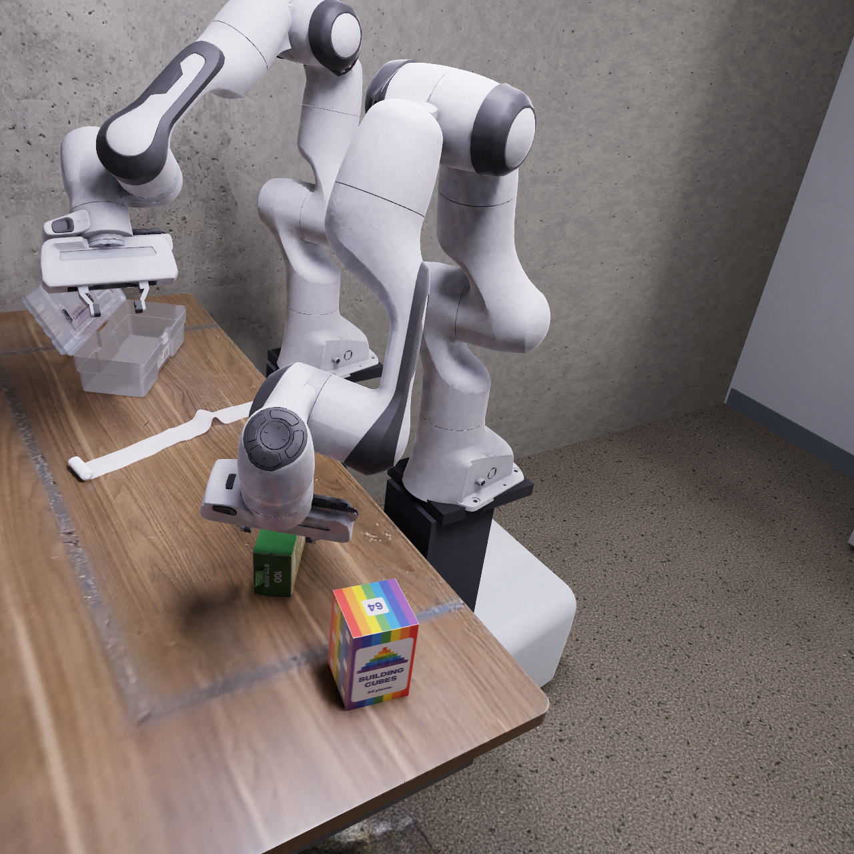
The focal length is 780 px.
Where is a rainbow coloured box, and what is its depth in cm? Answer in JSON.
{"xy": [359, 611], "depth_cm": 93.5}
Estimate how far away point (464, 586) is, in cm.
145.9
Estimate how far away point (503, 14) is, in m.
2.130
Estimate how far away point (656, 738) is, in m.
2.031
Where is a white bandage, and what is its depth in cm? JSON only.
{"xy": [97, 468], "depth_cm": 132.9}
